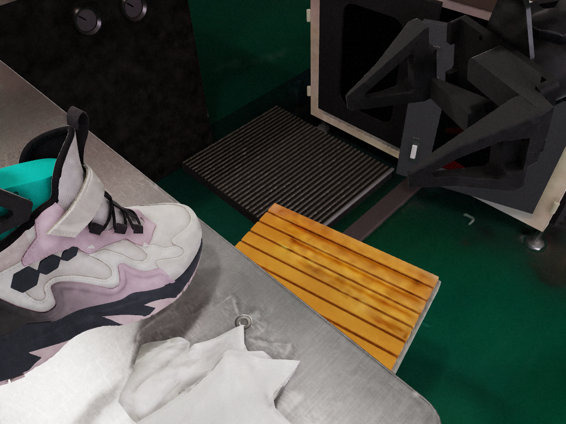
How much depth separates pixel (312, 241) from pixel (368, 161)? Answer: 0.9 metres
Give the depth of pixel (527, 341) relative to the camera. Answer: 1.3 metres
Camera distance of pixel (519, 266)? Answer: 1.5 metres
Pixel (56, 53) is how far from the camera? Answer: 1.3 metres
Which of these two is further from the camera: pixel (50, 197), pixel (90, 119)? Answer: pixel (90, 119)
